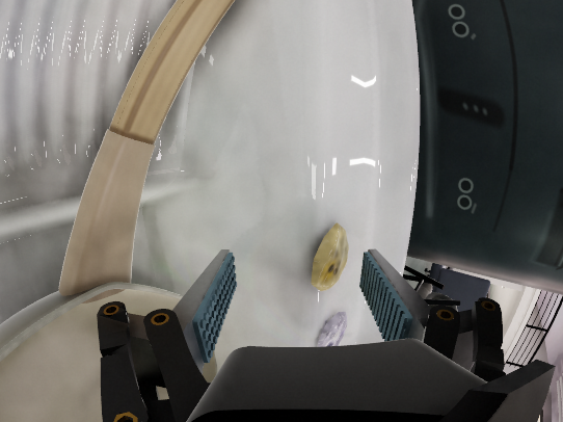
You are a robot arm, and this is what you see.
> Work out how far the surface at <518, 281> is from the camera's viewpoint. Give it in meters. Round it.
It's about 0.28 m away.
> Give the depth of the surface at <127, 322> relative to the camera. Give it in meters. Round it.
Roughly 0.07 m from the viewpoint.
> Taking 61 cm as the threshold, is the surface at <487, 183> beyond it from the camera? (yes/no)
no
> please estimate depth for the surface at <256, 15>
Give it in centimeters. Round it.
12 cm.
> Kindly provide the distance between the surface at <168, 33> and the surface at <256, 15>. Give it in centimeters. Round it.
Around 5 cm.
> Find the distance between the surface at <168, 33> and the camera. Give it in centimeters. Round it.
Close to 9 cm.
